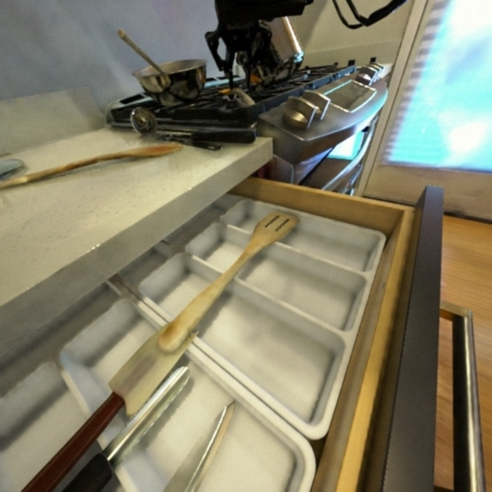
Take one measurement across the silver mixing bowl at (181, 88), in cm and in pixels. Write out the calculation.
True span ≈ 16.0 cm
Edge pixels: (143, 88), (205, 77)
Span in the image = sqrt((205 - 143)^2 + (88 - 77)^2) = 63 px
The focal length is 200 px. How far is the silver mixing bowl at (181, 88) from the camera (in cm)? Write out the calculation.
Depth = focal length * true span / span in the image = 200 * 16.0 / 63 = 50.8 cm
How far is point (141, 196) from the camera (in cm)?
24.2
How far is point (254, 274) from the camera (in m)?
0.33
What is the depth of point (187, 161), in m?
0.31
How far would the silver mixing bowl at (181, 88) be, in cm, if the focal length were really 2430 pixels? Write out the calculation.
Depth = focal length * true span / span in the image = 2430 * 16.0 / 63 = 617.1 cm
